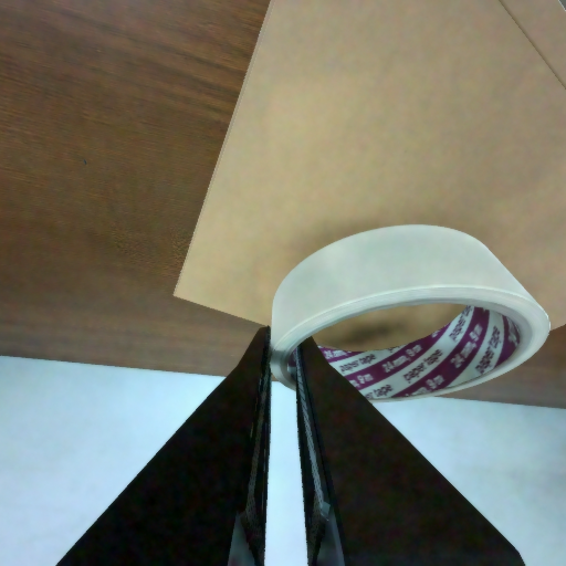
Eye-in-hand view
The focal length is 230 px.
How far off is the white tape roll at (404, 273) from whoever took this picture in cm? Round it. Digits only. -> 6
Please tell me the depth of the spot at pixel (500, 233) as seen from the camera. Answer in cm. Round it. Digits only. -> 9
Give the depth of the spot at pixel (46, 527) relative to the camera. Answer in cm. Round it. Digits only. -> 26
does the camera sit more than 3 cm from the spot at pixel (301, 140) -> Yep
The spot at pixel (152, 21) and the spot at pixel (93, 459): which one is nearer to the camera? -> spot at pixel (152, 21)
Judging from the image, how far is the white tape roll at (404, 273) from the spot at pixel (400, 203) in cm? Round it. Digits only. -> 4
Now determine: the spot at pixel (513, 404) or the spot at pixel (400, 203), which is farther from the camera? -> spot at pixel (513, 404)
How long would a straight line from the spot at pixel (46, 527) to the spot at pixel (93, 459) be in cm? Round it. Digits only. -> 6
